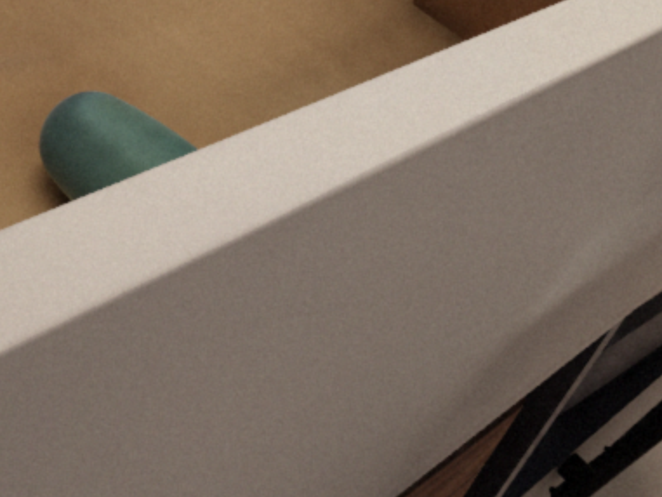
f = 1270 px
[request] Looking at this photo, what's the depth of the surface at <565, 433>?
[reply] Measured from the camera, the surface at <565, 433> is 638 millimetres away.
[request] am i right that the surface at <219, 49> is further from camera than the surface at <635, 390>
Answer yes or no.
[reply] no
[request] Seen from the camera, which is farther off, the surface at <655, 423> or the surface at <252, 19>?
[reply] In this photo, of the surface at <655, 423> and the surface at <252, 19>, the more distant one is the surface at <655, 423>.
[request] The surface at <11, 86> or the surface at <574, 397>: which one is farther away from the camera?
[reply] Of the surface at <11, 86> and the surface at <574, 397>, the more distant from the viewpoint is the surface at <574, 397>.
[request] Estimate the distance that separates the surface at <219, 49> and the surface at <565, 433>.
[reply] A straight line from the surface at <219, 49> to the surface at <565, 433> would be 377 millimetres long.
